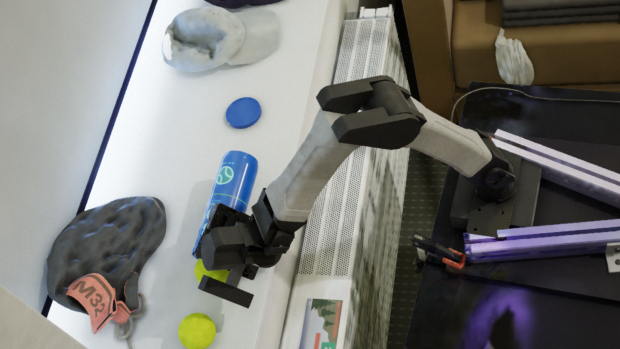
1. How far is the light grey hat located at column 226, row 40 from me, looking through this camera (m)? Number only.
1.66
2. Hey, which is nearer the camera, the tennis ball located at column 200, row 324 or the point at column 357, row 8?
tennis ball located at column 200, row 324
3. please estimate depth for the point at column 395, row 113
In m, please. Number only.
1.02
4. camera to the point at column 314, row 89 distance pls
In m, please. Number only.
1.69
